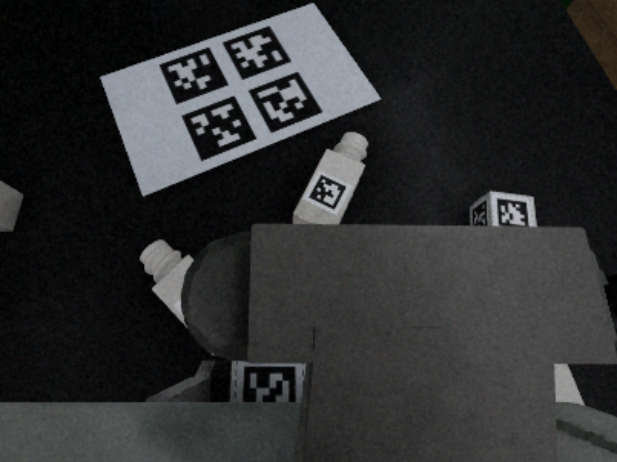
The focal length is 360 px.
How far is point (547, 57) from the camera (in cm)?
32.8
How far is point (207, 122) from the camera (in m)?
0.299
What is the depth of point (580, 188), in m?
0.279
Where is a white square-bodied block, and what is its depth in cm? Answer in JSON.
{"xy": [338, 168], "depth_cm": 25.2}
